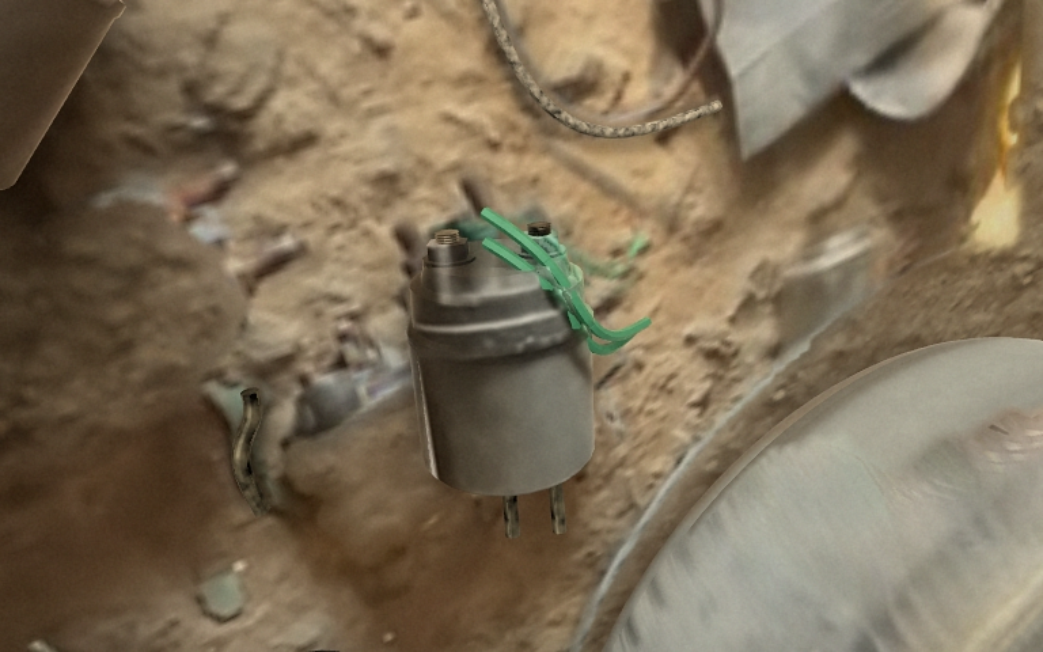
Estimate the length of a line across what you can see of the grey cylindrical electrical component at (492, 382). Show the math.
Actual size ≈ 5.7 cm
Endpoints: (414, 389), (593, 374)
Apparent size = sqrt((593 - 414)^2 + (389 - 374)^2) = 180 px
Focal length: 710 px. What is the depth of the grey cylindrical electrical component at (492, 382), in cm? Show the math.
Depth = focal length * actual size / apparent size = 710 * 5.7 / 180 = 22.5 cm
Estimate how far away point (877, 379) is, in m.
0.312
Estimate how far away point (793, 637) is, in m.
0.242
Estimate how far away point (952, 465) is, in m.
0.255
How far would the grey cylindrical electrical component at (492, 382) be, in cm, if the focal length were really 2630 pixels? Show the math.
Depth = focal length * actual size / apparent size = 2630 * 5.7 / 180 = 83.3 cm
